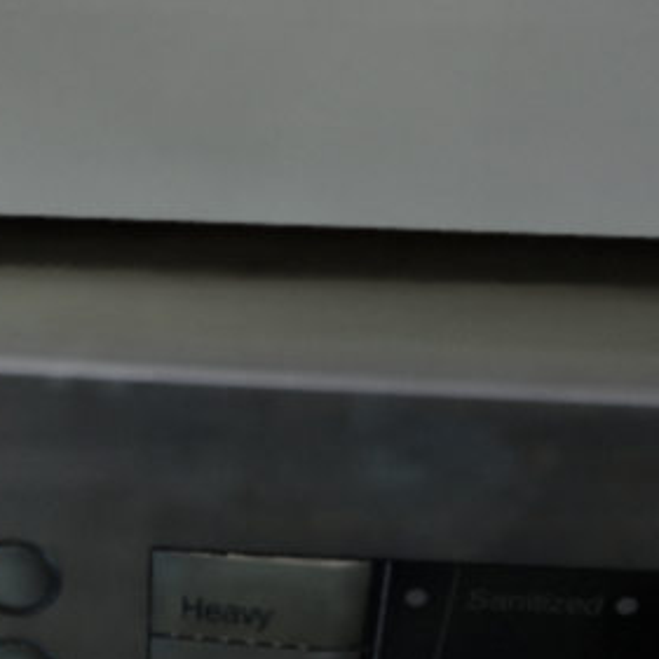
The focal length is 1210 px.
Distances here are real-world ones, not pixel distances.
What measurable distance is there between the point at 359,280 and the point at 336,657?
0.172 feet

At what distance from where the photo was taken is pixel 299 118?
14.2 centimetres

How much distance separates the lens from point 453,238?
0.175 meters

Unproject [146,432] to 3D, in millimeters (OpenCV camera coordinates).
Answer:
(-23, 13, 152)

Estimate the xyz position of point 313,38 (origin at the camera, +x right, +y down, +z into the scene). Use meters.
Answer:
(-0.002, -0.032, 0.135)

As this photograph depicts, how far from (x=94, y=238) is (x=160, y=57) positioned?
0.038 meters

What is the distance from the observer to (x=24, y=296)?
15.4cm

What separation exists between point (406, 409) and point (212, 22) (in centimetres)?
5.4

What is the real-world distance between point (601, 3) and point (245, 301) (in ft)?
0.186

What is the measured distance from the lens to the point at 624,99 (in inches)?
5.69

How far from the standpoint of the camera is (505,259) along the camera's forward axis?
172 mm

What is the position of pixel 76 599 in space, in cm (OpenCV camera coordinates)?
(-3.4, 3.7, 16.3)

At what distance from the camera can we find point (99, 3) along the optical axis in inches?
5.08

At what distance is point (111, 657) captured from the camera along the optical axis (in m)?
0.169

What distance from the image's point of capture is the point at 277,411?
6.01 inches

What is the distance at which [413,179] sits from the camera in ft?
0.491

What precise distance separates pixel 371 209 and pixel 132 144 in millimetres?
31
